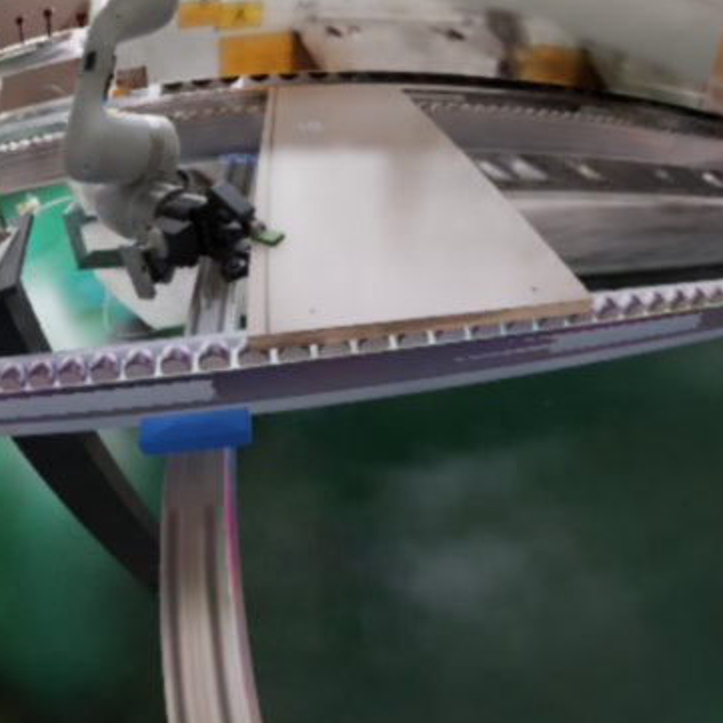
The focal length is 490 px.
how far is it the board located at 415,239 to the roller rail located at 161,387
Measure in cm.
32.1
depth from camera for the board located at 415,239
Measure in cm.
54.4
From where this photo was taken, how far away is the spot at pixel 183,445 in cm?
51.0
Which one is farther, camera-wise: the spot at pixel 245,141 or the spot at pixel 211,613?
spot at pixel 245,141
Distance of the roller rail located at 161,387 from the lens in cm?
44.5
